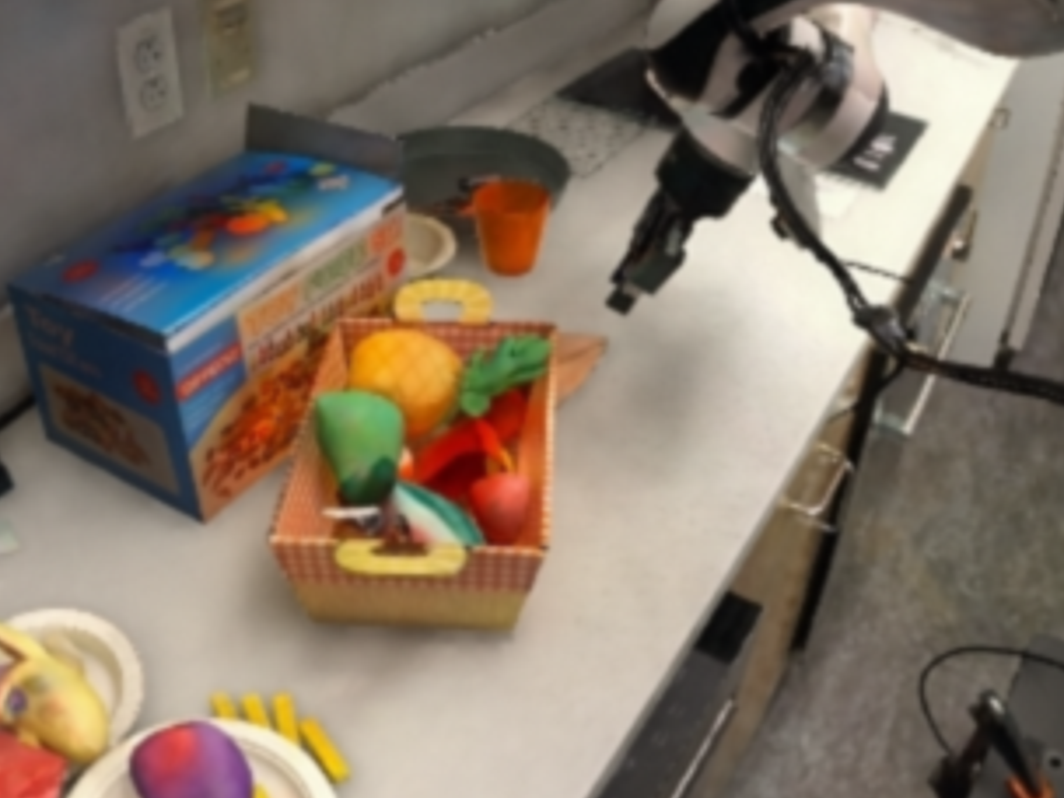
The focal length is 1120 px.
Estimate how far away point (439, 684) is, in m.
0.752
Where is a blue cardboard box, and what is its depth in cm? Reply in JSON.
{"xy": [239, 292], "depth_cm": 78.6}
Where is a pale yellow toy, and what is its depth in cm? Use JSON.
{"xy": [40, 708], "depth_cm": 65.3}
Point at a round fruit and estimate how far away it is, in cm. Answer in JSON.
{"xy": [411, 379], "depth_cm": 82.6}
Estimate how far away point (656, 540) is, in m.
0.856
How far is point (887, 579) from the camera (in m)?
2.067
